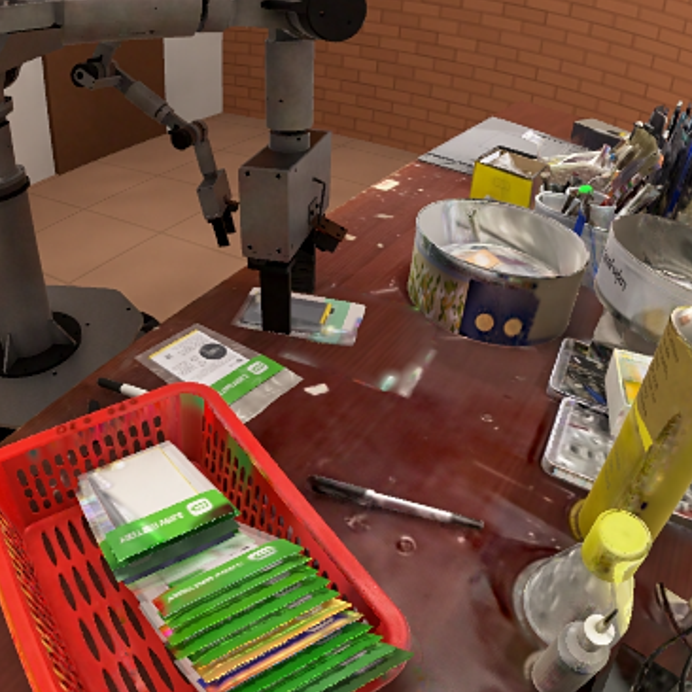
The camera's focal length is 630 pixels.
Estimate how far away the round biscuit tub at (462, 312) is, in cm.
70.7
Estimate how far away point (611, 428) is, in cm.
54.3
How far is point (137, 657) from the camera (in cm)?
37.0
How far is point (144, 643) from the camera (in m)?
0.377
